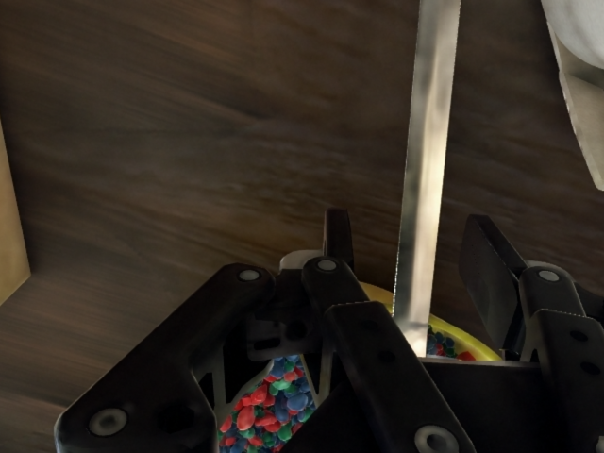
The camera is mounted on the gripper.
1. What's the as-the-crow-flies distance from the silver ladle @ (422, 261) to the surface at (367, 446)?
9.7 centimeters
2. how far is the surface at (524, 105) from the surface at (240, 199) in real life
12.7 centimeters
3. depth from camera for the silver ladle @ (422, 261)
16.7 centimeters
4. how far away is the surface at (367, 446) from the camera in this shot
7.7 centimeters
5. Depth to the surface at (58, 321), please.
26.3 centimeters
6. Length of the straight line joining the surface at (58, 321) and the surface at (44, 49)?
13.4 centimeters
